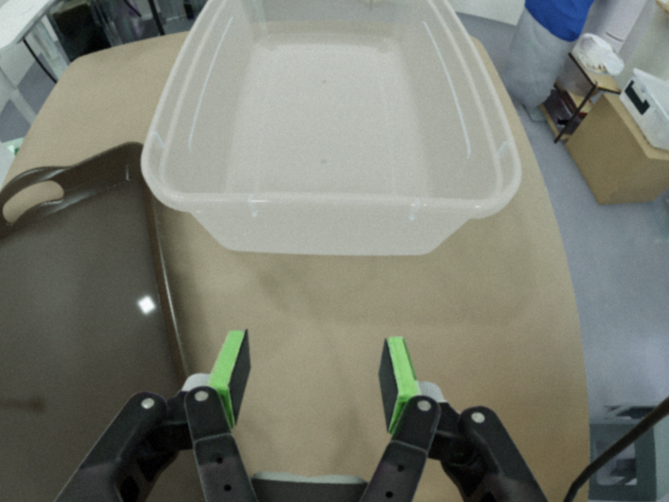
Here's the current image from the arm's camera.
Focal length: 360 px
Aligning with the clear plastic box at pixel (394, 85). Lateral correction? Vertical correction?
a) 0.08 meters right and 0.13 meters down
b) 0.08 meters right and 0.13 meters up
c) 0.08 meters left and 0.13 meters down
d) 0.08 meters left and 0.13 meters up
b

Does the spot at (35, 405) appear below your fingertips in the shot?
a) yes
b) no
a

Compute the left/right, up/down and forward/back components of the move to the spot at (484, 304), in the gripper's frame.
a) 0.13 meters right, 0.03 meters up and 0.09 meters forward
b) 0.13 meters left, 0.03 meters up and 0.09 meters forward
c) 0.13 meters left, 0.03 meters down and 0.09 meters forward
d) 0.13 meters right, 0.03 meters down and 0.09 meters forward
d

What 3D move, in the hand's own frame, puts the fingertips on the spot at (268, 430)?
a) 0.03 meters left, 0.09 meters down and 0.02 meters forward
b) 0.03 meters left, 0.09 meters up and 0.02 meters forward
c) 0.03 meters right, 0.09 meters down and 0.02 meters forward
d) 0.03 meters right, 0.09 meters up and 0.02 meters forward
a

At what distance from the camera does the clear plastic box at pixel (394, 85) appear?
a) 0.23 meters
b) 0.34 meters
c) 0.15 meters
b

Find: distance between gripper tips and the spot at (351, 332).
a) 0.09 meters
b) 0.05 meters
a

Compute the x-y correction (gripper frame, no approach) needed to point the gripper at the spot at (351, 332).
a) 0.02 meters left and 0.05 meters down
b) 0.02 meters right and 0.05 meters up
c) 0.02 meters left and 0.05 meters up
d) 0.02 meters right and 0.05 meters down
d

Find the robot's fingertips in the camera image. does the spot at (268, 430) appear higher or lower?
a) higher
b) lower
b

